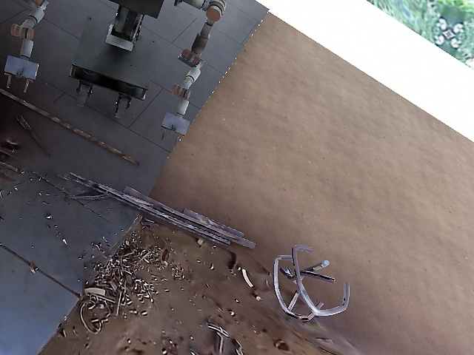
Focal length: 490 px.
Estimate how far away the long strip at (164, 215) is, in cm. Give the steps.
Real size ≈ 104.0 cm
Edges: (68, 174), (229, 244)
Apparent size = √((229 - 68)² + (244 - 174)²) = 176 px
Distance = focal length × real size / apparent size = 490 × 104.0 / 176 = 289.5 cm
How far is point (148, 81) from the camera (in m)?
3.093
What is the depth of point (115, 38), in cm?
319.2
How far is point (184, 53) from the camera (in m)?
2.976
